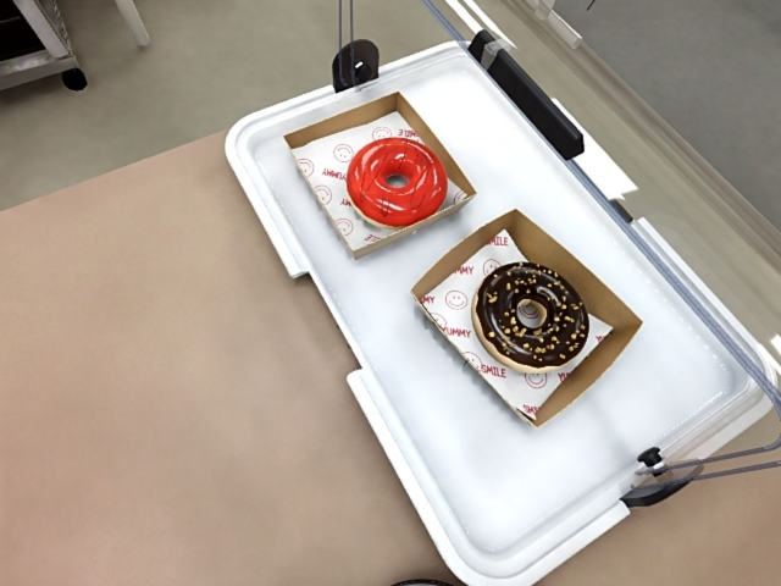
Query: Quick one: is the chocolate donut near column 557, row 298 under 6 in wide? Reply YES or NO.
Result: YES
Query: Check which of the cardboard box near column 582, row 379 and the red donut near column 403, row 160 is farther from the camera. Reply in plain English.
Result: Seen from the camera, of the cardboard box near column 582, row 379 and the red donut near column 403, row 160 the further one is the red donut.
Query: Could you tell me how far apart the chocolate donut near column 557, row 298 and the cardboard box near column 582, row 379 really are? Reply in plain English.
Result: The direct distance between the chocolate donut near column 557, row 298 and the cardboard box near column 582, row 379 works out to 2.6 in.
